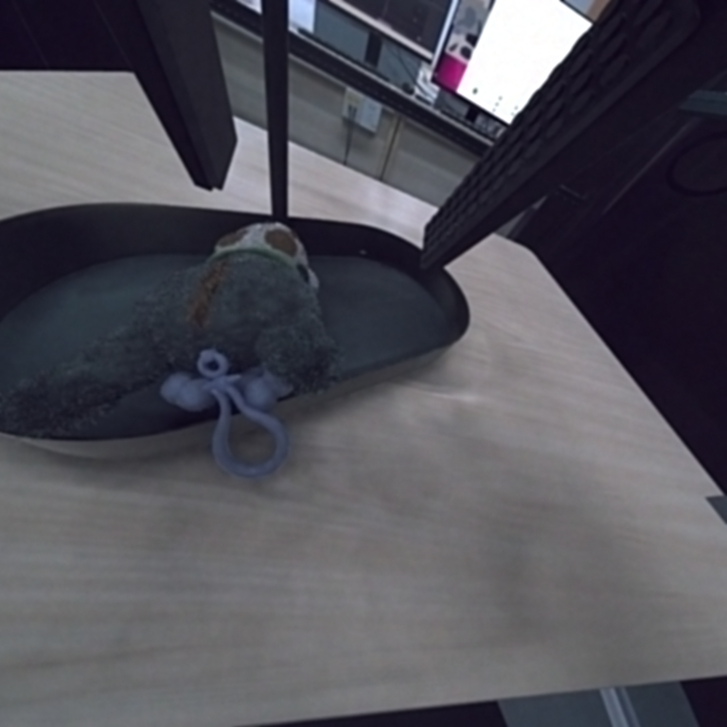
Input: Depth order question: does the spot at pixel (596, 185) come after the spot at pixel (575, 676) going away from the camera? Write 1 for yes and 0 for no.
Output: 1
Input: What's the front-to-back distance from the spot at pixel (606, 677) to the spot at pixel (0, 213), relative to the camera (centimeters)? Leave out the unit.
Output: 3
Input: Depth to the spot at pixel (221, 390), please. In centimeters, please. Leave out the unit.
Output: 8
